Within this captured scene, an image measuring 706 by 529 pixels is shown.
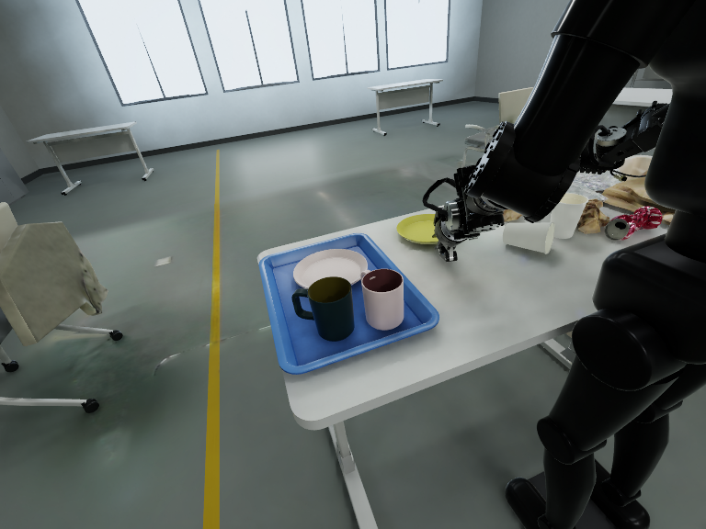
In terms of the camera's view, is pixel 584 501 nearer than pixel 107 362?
Yes

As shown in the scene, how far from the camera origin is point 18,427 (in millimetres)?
1426

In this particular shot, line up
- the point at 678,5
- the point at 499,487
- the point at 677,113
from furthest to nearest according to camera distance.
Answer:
1. the point at 499,487
2. the point at 677,113
3. the point at 678,5

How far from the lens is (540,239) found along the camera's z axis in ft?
2.537

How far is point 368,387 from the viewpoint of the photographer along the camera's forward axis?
53.6 cm

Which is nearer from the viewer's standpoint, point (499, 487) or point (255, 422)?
point (499, 487)

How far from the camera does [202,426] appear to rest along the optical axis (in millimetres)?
1337

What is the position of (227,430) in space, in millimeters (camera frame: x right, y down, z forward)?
(-506, 669, 1312)

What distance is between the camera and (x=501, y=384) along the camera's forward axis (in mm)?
1359

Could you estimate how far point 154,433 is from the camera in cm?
133.5

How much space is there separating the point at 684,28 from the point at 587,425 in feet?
2.061

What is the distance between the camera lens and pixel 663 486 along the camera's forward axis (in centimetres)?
100.3

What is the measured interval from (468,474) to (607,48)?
1.212 metres

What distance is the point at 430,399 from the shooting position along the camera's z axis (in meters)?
1.332

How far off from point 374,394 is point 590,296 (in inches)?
19.41

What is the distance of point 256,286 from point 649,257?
200.5cm

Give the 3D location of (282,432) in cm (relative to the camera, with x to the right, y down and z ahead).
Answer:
(-27.7, 66.0, 128.1)

